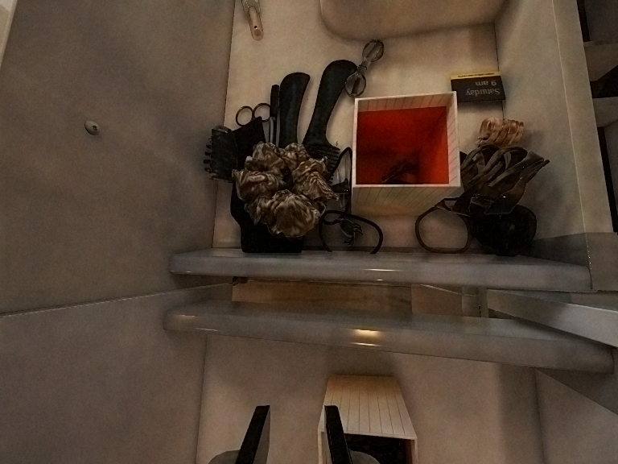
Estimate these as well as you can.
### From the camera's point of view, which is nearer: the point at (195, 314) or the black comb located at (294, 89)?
I'd say the point at (195, 314).

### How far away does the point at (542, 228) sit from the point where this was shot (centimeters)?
That's 19.0 centimetres.

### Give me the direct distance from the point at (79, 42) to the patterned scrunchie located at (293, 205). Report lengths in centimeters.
approx 16.9 centimetres

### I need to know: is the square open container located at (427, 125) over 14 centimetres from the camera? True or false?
True

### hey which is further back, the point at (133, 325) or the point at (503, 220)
My answer is the point at (503, 220).

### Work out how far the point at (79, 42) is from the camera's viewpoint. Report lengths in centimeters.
It's about 14.1 centimetres away.

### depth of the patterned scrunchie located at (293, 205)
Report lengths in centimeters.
19.2 centimetres or so.

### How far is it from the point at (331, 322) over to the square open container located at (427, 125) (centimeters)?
18.8 centimetres

